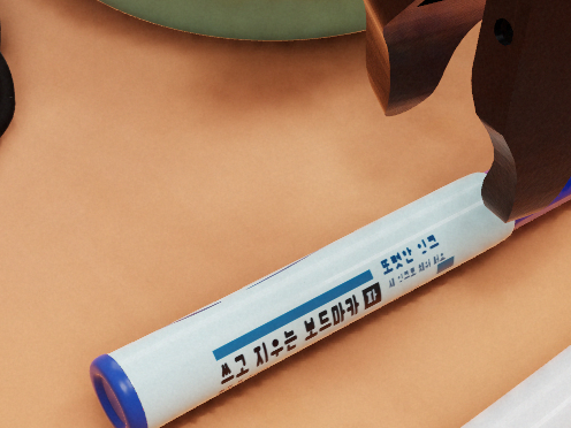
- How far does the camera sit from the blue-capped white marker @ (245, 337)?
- 12.2 inches
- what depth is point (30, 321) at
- 13.0 inches
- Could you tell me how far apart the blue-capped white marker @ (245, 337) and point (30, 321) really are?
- 2.0 inches
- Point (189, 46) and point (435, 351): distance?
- 4.3 inches
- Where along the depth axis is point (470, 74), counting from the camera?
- 15.0 inches
